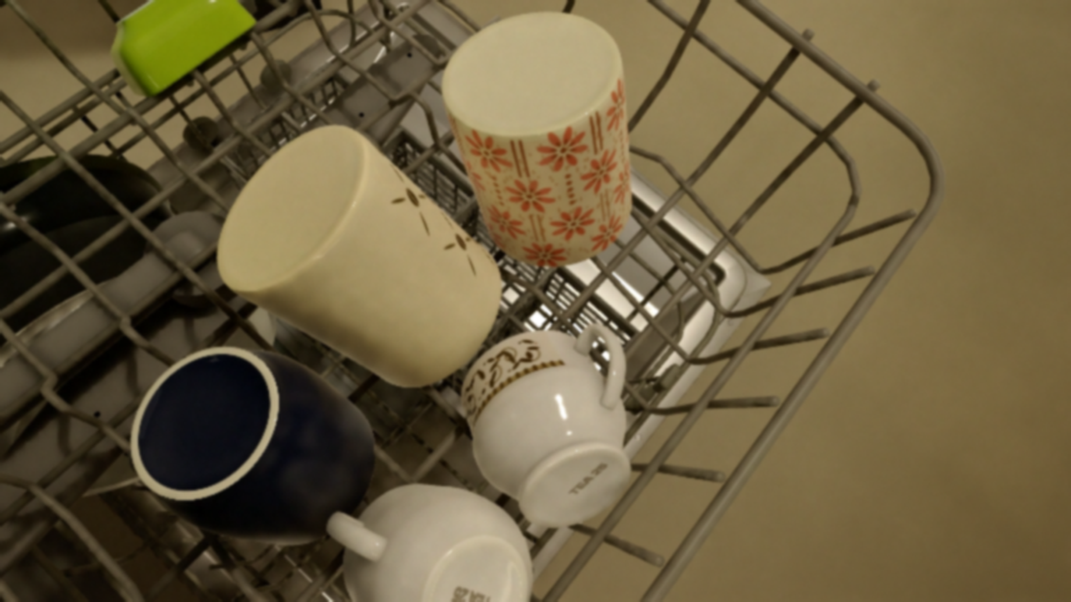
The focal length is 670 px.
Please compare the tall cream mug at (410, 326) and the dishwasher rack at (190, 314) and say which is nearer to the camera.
the tall cream mug

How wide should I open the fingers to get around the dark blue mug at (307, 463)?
3.8 in

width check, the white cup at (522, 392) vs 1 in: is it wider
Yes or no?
yes

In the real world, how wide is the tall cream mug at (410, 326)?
2.9 in

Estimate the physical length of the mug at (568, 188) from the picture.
4.7 in

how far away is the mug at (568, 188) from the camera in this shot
11.7 in

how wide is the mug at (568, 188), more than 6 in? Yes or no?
no

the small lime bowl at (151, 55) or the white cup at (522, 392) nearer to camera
the white cup

